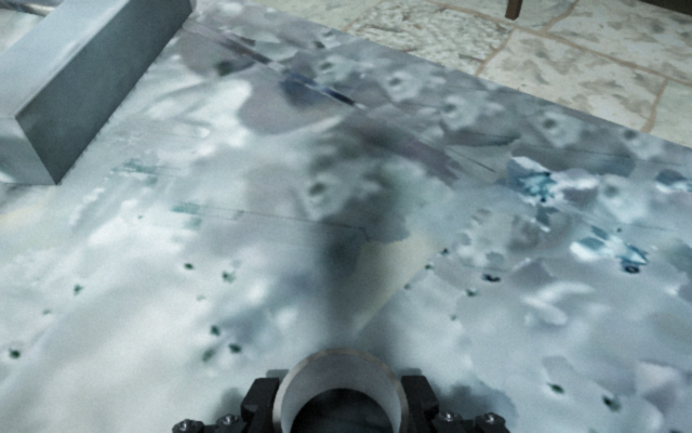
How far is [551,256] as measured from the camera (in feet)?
0.665

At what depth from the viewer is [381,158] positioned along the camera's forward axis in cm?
24.2

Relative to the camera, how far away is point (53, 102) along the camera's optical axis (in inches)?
8.69

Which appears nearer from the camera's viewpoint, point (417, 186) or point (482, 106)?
point (417, 186)

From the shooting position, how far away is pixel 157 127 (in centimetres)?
25.9

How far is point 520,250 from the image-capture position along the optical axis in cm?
20.5

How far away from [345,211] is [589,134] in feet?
0.440

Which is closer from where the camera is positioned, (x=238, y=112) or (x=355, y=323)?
(x=355, y=323)

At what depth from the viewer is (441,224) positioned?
0.214 metres

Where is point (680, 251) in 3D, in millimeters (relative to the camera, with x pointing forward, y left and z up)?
(204, -136, -14)

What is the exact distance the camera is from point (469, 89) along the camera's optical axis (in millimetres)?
280

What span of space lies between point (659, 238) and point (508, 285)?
7.1 cm

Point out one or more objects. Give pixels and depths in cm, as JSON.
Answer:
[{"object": "clamp", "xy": [383, 386], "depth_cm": 15.0}]

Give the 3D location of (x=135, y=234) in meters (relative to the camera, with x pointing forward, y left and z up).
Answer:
(0.211, 0.089, -0.008)

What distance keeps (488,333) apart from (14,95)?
213mm

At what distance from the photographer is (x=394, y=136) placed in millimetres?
253

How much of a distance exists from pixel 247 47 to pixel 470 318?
21.9 cm

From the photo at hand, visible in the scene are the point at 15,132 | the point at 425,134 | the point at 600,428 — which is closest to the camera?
the point at 600,428
